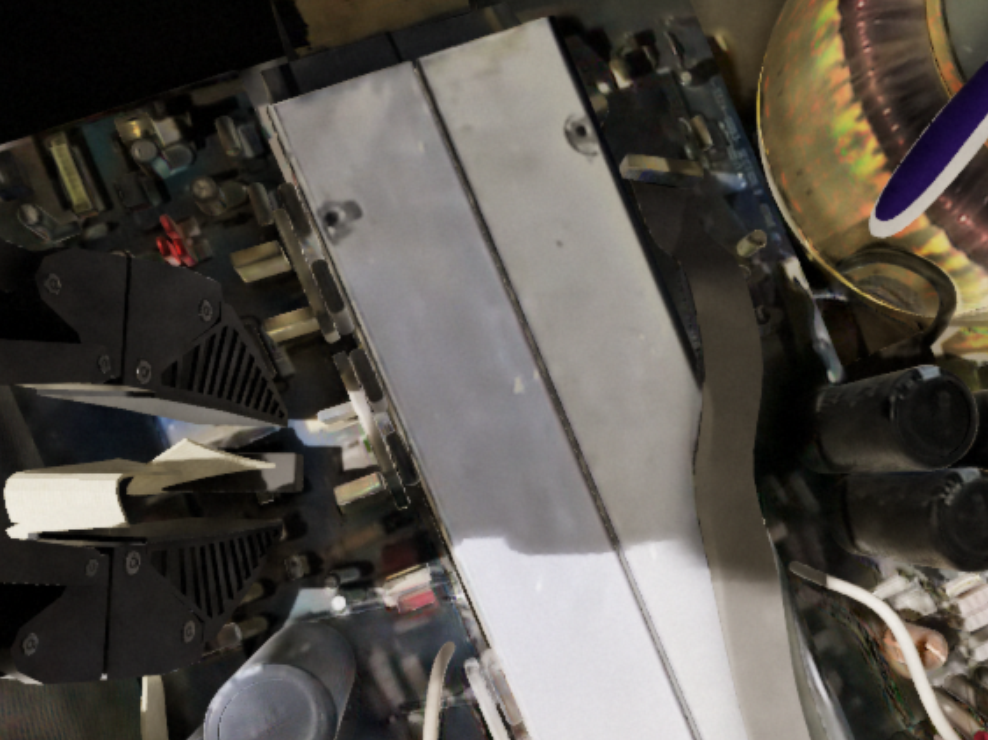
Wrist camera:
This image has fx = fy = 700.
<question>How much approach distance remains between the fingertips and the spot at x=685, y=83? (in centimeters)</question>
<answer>4</answer>
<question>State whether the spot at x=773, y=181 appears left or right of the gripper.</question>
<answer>right</answer>
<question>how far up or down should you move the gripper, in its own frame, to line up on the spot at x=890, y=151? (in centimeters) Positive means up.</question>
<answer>10</answer>
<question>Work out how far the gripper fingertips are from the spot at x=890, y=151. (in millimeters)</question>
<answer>216</answer>
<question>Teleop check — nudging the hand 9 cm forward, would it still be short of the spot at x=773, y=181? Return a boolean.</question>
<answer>False</answer>
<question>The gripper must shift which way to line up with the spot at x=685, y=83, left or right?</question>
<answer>right</answer>
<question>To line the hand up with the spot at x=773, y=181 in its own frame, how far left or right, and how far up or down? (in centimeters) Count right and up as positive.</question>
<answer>[17, 11]</answer>
